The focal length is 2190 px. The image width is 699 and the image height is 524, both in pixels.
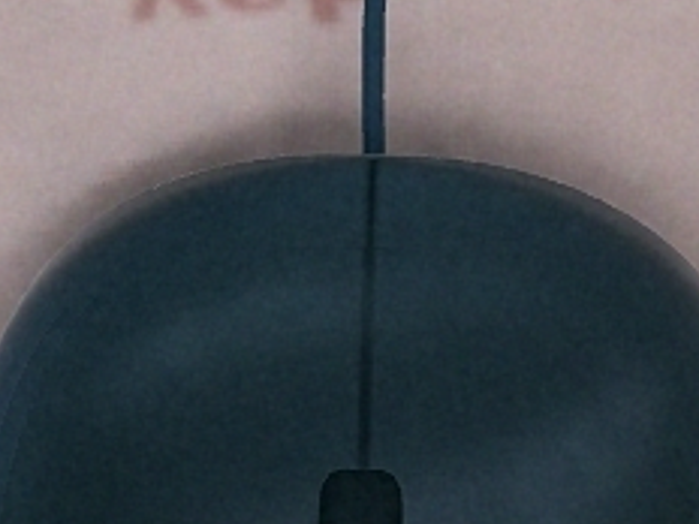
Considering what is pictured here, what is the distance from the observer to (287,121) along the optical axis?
7.10 inches

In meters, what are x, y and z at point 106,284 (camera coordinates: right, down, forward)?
(-0.018, 0.002, 0.160)

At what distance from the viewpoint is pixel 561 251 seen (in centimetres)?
15.9

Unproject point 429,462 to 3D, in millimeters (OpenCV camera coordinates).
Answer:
(6, 14, 154)

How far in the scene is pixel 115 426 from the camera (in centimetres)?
15.7

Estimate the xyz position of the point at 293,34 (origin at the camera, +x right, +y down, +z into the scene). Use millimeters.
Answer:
(-4, -18, 178)

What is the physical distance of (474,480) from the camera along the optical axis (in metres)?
0.154

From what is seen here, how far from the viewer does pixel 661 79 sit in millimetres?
178

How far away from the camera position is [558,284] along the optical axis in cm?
15.7

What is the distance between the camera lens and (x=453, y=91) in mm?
179

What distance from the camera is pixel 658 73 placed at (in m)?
0.178

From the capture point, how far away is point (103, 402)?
157 mm
